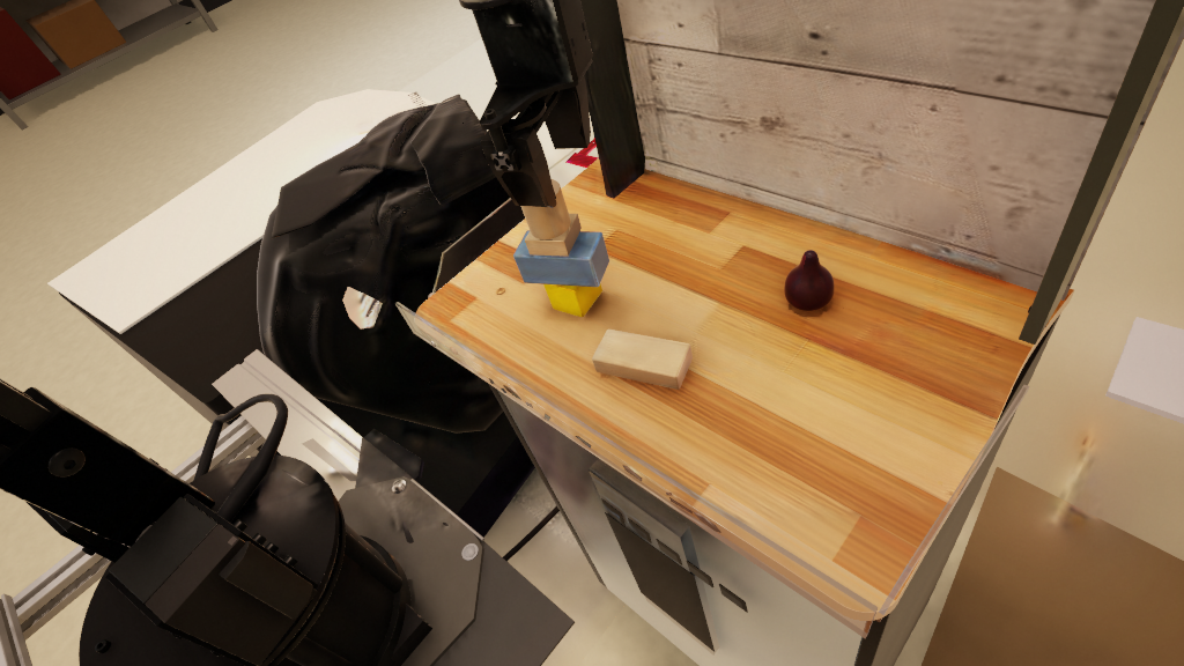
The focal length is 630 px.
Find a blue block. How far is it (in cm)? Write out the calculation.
Position in the image: (583, 267)
Endpoints: (513, 257), (609, 259)
Size in pixels = sqrt((609 - 513)**2 + (259 - 257)**2) = 96 px
Physical size ~ 6.9 cm
Distance = focal length * physical size / size in pixels = 630 * 6.9 / 96 = 45.3 cm
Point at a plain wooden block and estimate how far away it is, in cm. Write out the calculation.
Position in the image: (652, 365)
Endpoints: (596, 349), (689, 367)
Size in pixels = sqrt((689 - 596)**2 + (367 - 349)**2) = 95 px
Physical size ~ 6.4 cm
Distance = focal length * physical size / size in pixels = 630 * 6.4 / 95 = 42.4 cm
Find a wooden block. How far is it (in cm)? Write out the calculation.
Position in the image: (533, 248)
Endpoints: (529, 252), (580, 230)
Size in pixels = sqrt((580 - 529)**2 + (252 - 230)**2) = 56 px
Physical size ~ 3.9 cm
Distance = focal length * physical size / size in pixels = 630 * 3.9 / 56 = 43.9 cm
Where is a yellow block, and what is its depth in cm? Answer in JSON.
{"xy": [581, 305], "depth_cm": 46.4}
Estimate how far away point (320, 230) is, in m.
0.635
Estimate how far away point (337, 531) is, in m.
0.250
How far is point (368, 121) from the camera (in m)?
0.884
